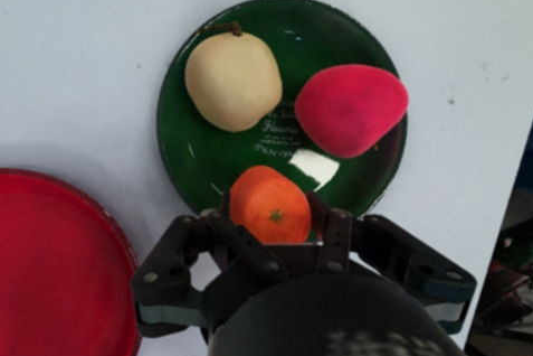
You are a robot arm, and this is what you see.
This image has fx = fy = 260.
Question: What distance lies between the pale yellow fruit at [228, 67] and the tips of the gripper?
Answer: 107 millimeters

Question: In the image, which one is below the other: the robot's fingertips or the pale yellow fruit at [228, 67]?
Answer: the robot's fingertips

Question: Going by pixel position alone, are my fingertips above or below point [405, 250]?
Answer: above

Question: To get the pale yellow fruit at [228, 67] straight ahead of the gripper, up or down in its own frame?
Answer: up

